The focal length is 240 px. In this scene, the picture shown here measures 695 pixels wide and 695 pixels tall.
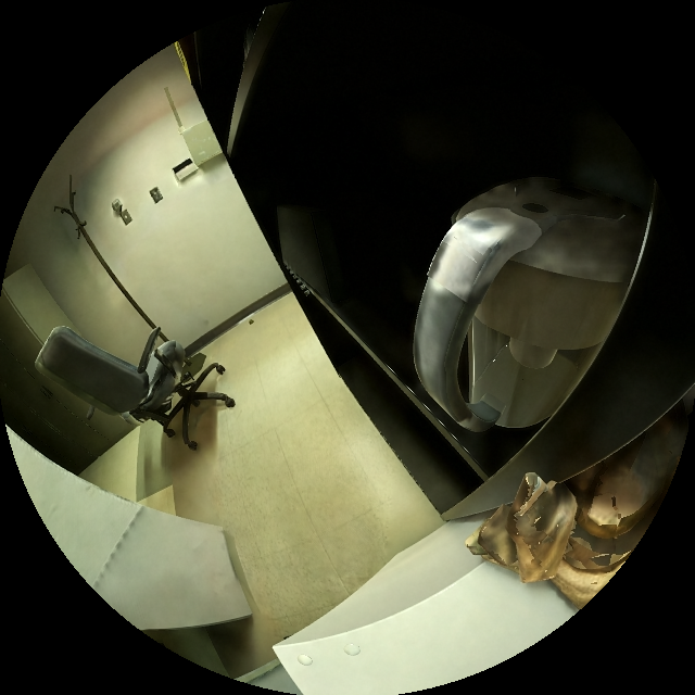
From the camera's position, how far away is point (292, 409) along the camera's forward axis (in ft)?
4.068

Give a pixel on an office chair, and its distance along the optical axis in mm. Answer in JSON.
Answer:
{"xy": [152, 396], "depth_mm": 849}

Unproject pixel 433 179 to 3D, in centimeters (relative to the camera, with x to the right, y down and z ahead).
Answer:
(17.4, -33.8, 38.4)

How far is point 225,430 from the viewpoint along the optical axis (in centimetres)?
126.6

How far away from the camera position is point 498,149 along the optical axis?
0.223 meters

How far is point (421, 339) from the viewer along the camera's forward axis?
12.7 cm

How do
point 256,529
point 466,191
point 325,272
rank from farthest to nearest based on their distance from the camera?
point 256,529
point 325,272
point 466,191

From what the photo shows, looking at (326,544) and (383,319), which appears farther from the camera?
(326,544)

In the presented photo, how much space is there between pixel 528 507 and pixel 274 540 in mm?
1124

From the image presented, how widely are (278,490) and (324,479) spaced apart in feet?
0.761

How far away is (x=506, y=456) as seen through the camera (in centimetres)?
20.6

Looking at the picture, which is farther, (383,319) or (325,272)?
(325,272)

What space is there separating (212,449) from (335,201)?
1.433m

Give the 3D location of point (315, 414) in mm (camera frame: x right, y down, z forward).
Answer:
(-162, 337, 1183)

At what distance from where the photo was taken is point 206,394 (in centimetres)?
131.6

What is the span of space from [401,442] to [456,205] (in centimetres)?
83.9

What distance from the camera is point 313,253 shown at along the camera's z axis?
502mm

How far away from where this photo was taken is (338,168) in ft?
2.151
